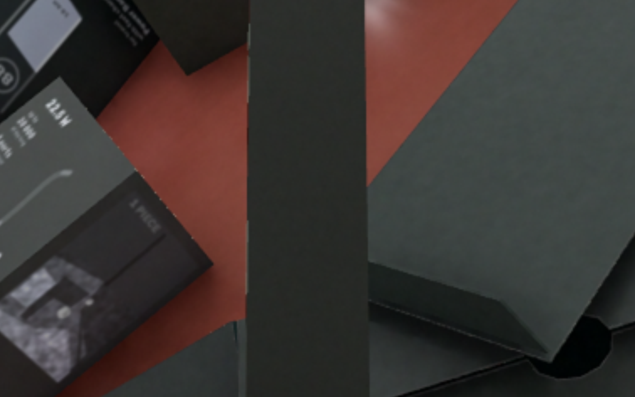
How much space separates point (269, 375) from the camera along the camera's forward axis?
0.358ft

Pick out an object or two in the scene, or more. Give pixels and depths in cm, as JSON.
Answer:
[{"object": "flat black box", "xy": [328, 214], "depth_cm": 11.2}]

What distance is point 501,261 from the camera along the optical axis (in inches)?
12.77

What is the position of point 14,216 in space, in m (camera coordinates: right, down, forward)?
(-0.132, 0.008, 0.478)

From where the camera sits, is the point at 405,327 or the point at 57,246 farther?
the point at 57,246

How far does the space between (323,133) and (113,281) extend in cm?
38.5

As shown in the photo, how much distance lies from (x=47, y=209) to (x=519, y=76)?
0.688ft

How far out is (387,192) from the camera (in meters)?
0.37

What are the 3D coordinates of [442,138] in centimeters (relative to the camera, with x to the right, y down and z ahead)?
(4.2, -2.0, 37.5)

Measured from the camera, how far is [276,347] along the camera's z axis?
0.11 metres

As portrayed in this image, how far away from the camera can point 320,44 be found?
0.12m

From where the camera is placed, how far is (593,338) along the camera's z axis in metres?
0.39

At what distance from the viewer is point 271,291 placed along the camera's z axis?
4.35 inches

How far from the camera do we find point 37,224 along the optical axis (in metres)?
0.47

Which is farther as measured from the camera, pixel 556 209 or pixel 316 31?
pixel 556 209

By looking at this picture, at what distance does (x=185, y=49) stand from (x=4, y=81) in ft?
0.32

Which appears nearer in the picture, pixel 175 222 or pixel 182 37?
pixel 175 222
